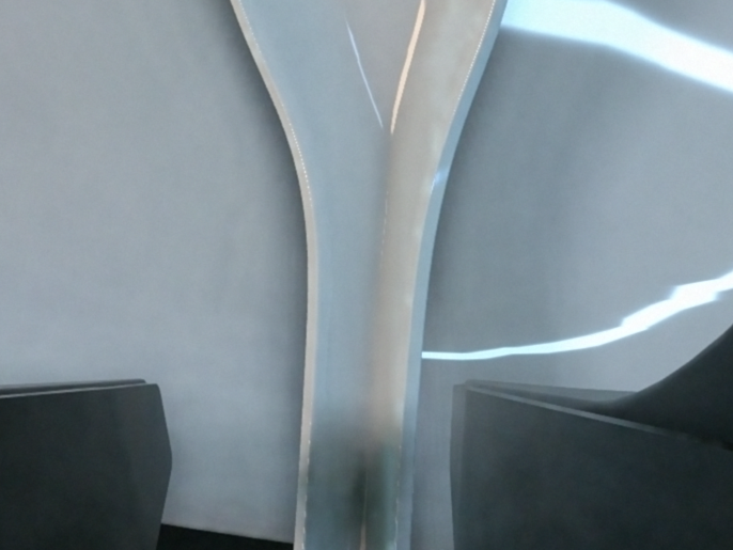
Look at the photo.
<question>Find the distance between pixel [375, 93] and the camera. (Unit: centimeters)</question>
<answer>Maybe 14.2 cm.</answer>
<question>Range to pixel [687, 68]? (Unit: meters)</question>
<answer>Depth: 0.144 m.</answer>
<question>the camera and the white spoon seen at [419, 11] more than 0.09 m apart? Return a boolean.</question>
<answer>true</answer>
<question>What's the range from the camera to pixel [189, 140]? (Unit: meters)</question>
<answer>0.146 m or so.</answer>
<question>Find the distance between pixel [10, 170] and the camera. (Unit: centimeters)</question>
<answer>14.6 cm.</answer>
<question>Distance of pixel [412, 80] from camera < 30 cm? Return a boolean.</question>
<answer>true</answer>
